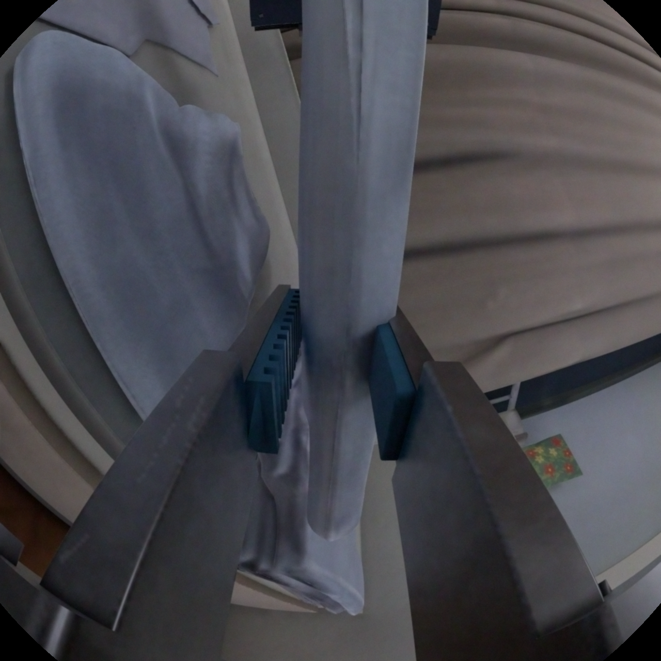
I'd like the distance from the camera to the pale cloth at (138, 175). -> around 122 millimetres
I'd like the distance from the camera to the folded cloth at (337, 107). -> around 41 millimetres
I'd like the distance from the camera to point (532, 531). -> around 15 millimetres
I'd like the distance from the camera to point (525, 333). -> around 858 millimetres
I'd like the distance from the camera to point (470, 163). -> around 608 millimetres
I'd like the distance from the camera to point (104, 574). -> around 10 millimetres
